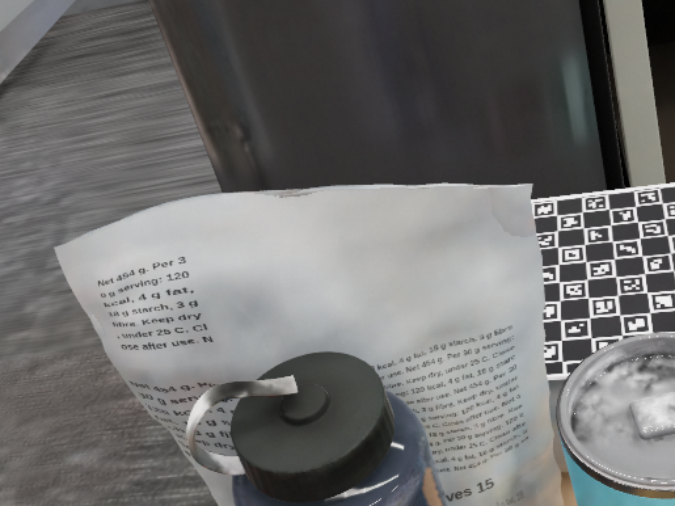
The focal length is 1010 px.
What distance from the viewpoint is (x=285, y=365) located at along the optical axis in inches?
18.21

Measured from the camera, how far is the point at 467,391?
0.50m

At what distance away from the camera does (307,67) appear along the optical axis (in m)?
0.97

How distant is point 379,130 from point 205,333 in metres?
0.57

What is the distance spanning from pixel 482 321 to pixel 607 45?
1092 millimetres

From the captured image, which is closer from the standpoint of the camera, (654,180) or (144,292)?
(144,292)

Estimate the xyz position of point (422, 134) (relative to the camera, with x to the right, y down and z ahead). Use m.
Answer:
(0.087, -0.121, 1.030)

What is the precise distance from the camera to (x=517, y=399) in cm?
51.4

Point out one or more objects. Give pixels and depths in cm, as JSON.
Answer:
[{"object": "light blue tumbler", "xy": [650, 456], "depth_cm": 41.8}]

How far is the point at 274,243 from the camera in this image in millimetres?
458

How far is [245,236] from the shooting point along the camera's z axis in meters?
0.46

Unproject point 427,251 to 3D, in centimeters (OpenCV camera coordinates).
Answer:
(4.2, -0.1, 46.4)

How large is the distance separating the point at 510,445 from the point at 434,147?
1.812ft

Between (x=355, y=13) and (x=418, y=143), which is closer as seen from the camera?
(x=355, y=13)

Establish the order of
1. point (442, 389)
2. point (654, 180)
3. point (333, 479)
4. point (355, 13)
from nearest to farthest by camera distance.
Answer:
point (333, 479), point (442, 389), point (355, 13), point (654, 180)

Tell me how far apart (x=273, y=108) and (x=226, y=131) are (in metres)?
0.05

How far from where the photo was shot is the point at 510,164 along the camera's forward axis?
106.9 centimetres

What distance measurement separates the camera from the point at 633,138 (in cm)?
107.8
